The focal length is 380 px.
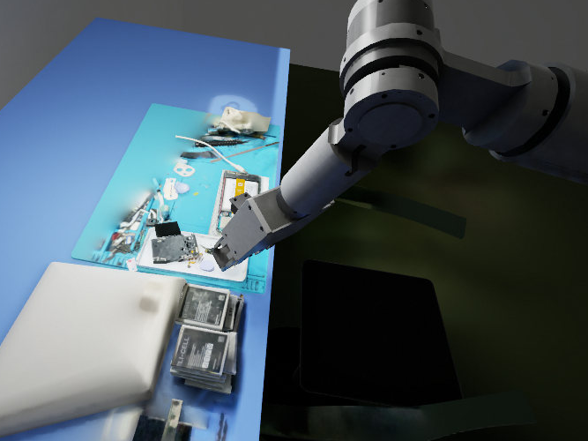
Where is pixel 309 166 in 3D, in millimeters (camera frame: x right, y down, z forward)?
(11, -43, 306)

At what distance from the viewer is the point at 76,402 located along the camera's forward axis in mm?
378

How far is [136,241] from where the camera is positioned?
0.56m

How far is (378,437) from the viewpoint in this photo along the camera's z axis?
0.58m

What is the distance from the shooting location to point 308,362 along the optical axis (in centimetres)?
81.1

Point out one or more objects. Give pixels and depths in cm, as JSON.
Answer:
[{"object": "beige rag", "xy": [229, 119], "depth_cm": 78.9}, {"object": "battery", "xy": [192, 312], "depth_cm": 45.6}, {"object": "office chair", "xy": [308, 375], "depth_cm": 79.1}, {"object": "blue repair mat", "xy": [152, 145], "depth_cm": 72.6}, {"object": "white rectangular tray", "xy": [203, 240], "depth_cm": 59.5}]

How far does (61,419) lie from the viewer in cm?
37.7

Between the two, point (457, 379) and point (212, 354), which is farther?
point (457, 379)

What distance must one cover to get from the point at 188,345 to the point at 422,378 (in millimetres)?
608

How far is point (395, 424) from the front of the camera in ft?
1.97

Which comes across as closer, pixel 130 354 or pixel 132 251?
pixel 130 354

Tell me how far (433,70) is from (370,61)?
3.9cm

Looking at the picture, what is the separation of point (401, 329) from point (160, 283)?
63.4cm

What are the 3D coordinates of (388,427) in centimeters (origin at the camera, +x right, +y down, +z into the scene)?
(13.9, 31.5, 59.5)

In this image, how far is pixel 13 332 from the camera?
397mm

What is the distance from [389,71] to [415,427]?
56.0cm

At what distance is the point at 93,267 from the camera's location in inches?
18.89

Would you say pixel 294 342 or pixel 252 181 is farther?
pixel 294 342
